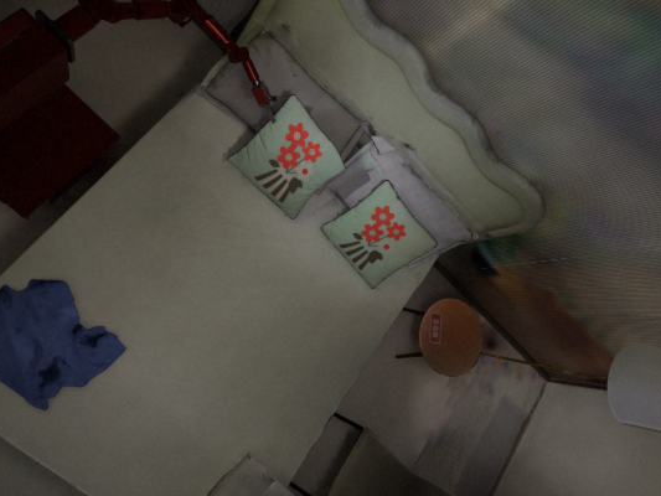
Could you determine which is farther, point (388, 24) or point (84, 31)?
point (388, 24)

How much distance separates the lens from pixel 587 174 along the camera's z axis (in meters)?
2.043

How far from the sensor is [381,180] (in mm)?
2370

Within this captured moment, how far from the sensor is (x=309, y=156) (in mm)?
2193

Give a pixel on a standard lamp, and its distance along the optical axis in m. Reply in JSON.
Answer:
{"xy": [636, 386], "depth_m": 2.154}

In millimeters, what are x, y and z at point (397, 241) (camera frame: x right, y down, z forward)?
(322, -33, 2359)

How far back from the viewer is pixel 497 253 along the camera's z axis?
2.866 m

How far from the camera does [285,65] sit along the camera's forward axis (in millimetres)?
2232

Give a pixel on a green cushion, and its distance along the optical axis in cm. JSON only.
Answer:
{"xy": [288, 156], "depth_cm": 217.2}

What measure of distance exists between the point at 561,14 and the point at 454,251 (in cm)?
171.2

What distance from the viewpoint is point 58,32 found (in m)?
1.577

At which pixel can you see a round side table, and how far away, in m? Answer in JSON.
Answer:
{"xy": [444, 330], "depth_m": 2.850}

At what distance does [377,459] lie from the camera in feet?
8.303

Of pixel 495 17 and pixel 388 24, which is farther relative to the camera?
pixel 388 24

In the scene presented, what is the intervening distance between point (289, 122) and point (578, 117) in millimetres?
1145

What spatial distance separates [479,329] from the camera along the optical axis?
2.962m

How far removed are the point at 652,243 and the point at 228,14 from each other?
235.0 cm

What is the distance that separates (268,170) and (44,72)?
91.6cm

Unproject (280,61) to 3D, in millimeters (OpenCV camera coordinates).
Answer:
(-224, -845, 2224)

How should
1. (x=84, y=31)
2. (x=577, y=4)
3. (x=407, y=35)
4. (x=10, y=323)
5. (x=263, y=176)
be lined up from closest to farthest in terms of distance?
(x=577, y=4)
(x=84, y=31)
(x=10, y=323)
(x=407, y=35)
(x=263, y=176)
